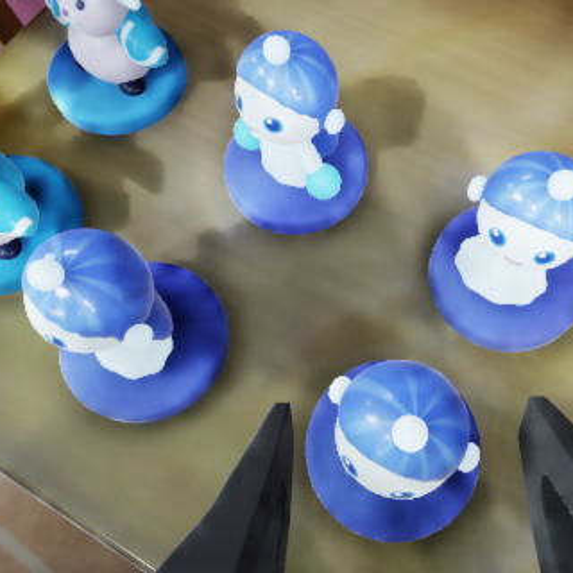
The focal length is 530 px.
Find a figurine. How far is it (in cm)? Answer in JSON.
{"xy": [135, 76], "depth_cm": 16.9}
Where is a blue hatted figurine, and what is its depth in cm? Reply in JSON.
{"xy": [410, 444], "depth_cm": 8.9}
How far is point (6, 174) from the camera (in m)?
0.141
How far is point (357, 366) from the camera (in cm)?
14.9
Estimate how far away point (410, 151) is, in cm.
17.4
